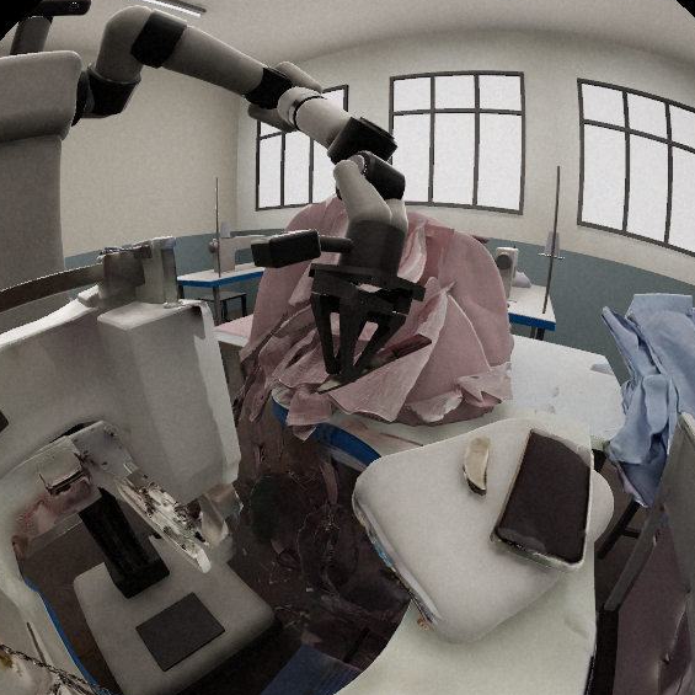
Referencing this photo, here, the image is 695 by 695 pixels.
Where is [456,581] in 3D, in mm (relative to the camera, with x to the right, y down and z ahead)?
(72, 153, 177)

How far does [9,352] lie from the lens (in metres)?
0.118

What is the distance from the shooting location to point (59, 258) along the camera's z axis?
345 millimetres

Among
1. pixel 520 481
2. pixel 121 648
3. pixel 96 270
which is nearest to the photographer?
pixel 96 270

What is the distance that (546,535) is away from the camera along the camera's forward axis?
0.629 ft

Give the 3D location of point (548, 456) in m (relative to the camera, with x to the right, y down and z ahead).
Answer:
(0.194, 0.103, 0.274)

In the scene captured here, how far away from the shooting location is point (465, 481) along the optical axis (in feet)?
0.910

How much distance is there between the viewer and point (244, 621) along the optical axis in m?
0.596

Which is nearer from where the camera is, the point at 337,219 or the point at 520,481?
the point at 520,481

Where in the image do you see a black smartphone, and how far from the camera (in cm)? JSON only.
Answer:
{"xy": [548, 530], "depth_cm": 19.6}

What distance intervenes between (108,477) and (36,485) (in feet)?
0.389

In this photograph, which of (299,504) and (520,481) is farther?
(299,504)

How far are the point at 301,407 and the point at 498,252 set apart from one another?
134.9 centimetres

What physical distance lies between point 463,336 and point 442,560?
412 millimetres

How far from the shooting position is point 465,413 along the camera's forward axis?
51.1 cm

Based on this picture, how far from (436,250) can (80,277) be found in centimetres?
56.7

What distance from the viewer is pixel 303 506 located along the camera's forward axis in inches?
42.13

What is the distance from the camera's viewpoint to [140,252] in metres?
0.159
